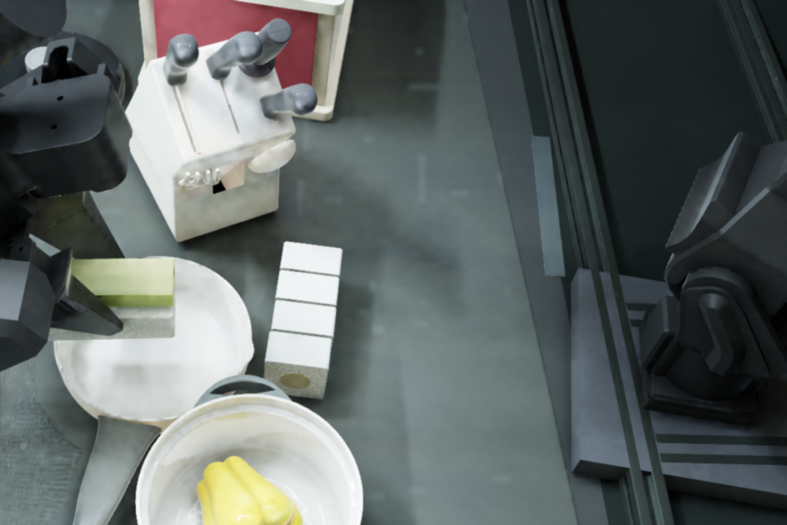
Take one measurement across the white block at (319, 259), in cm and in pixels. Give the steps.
Real size ~ 3.7 cm
Opposite edges: (282, 256), (341, 262)
Size in pixels = sqrt((341 - 282)**2 + (262 - 256)**2) = 59 px
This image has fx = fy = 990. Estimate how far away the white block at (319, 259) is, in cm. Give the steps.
Distance = focal length * real size / size in pixels = 990 * 3.7 / 59 = 62.1 cm
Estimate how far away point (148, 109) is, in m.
0.612
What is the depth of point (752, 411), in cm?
57.9
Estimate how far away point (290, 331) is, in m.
0.588
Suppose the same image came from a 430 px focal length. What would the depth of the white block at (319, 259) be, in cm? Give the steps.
Distance = focal length * real size / size in pixels = 430 * 3.7 / 59 = 27.0 cm
